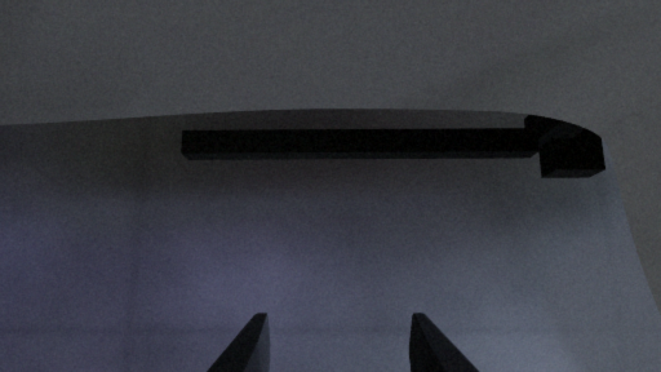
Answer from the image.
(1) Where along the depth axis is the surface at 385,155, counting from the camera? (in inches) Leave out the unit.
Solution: 23.7
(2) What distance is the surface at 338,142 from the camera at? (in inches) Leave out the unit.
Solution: 23.3
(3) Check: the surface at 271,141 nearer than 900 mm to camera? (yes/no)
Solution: yes
